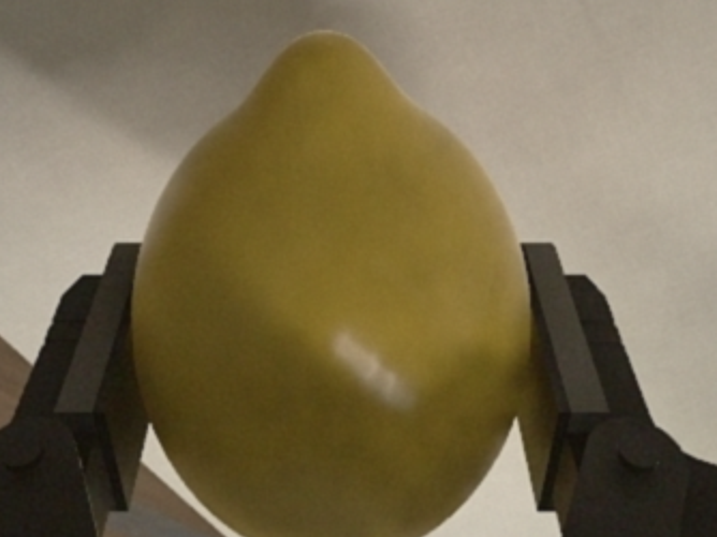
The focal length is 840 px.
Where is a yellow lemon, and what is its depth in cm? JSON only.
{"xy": [350, 325], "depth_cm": 10.1}
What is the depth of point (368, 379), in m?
0.10
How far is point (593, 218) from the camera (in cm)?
25.5
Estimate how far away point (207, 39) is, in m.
0.22
